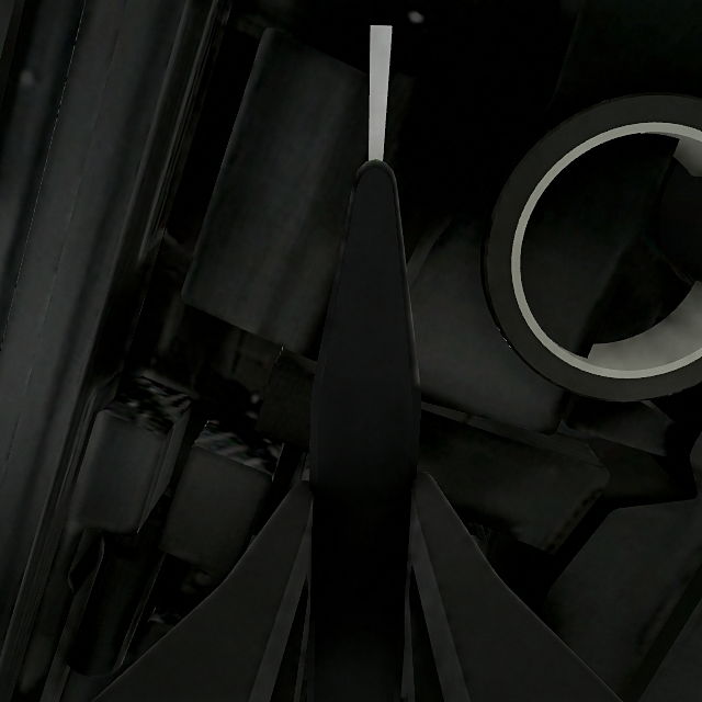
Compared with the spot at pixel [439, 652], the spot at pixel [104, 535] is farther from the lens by 80 mm.
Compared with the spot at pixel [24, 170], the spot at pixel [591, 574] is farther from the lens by 23 mm.
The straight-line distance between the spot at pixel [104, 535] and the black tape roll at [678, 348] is 127 mm.
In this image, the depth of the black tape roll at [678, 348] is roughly 119 mm.
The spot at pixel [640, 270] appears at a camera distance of 137 mm.
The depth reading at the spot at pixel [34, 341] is 118 mm.
